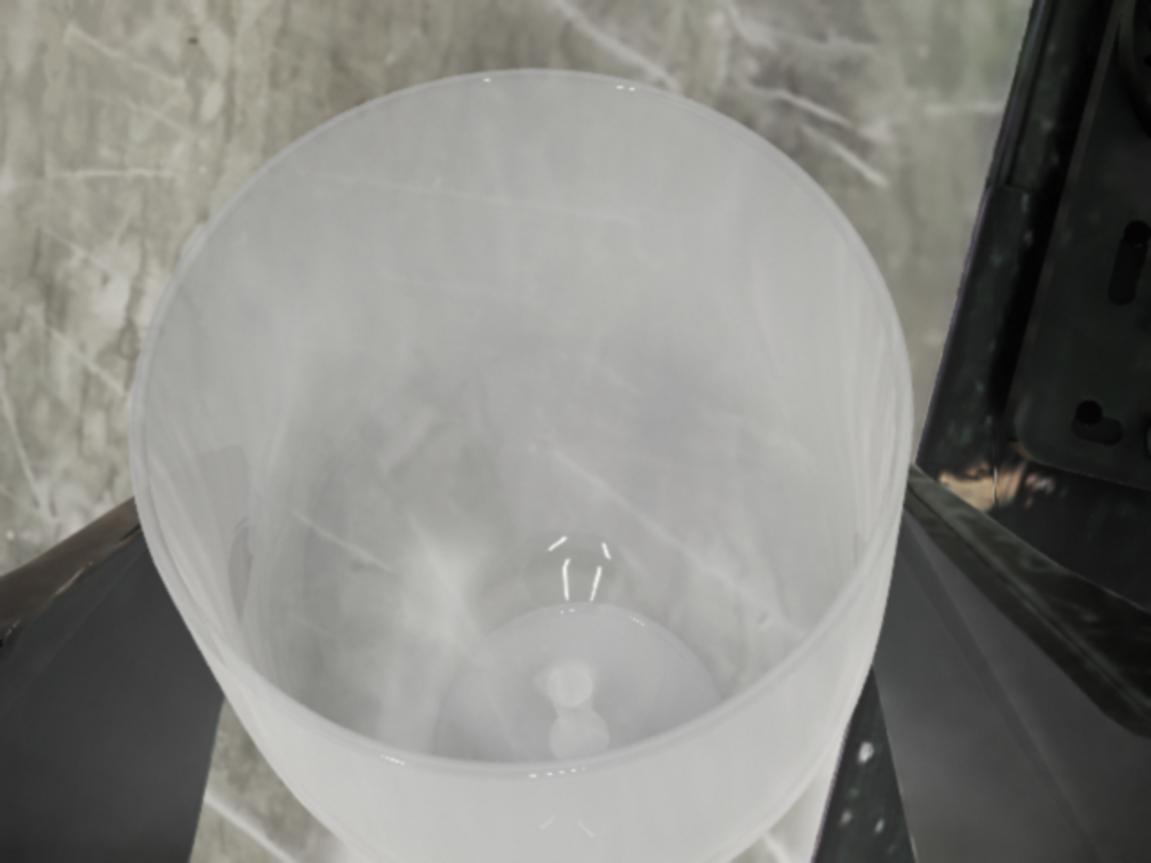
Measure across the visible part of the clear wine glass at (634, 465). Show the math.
Real size ≈ 6.7 cm
Endpoints: (129, 465), (908, 465)
Size in the image = 908 − 129 = 779 px
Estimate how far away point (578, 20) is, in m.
0.29
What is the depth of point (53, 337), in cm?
30.6
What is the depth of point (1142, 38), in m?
0.24
